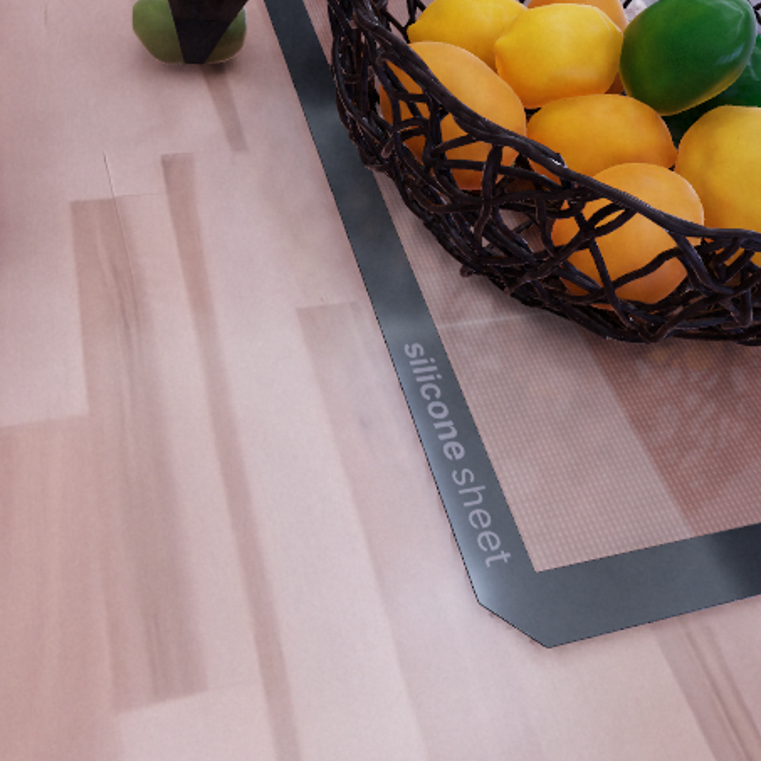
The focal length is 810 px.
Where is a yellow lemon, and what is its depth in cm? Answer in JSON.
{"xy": [526, 59], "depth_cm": 37.7}
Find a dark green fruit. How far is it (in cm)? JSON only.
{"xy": [687, 66], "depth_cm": 35.6}
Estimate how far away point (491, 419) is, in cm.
32.6
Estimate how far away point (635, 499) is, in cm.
31.3
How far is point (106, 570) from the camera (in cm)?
26.7
